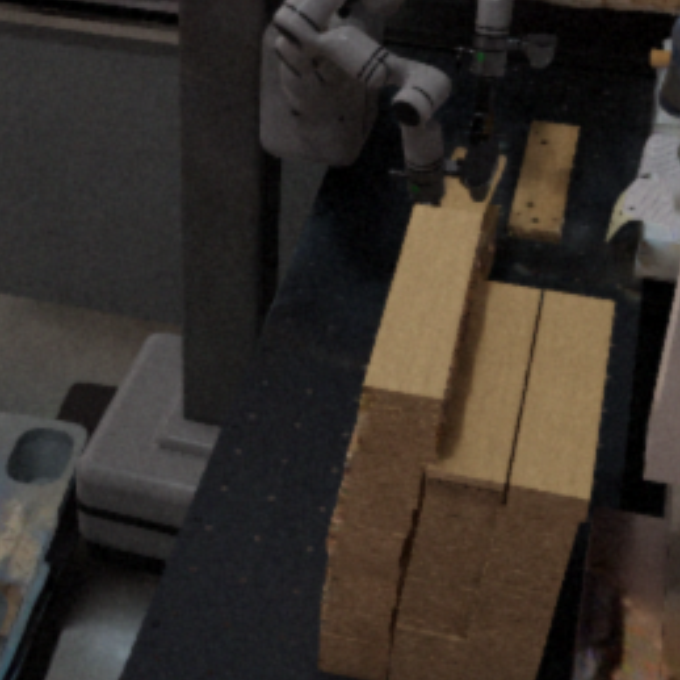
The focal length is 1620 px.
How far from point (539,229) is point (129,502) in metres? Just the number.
1.04
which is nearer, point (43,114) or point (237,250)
point (237,250)
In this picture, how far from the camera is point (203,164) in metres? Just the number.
2.98
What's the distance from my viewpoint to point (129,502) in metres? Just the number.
3.35
